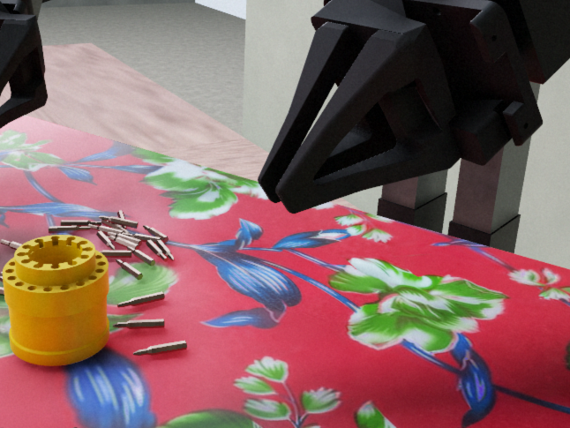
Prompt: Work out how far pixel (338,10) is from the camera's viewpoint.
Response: 33.8 centimetres

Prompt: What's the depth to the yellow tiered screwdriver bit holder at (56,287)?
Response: 35.0 centimetres

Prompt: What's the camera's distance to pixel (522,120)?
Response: 31.0 centimetres

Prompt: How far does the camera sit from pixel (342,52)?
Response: 32.3 centimetres

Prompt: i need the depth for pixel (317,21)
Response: 34.4 centimetres

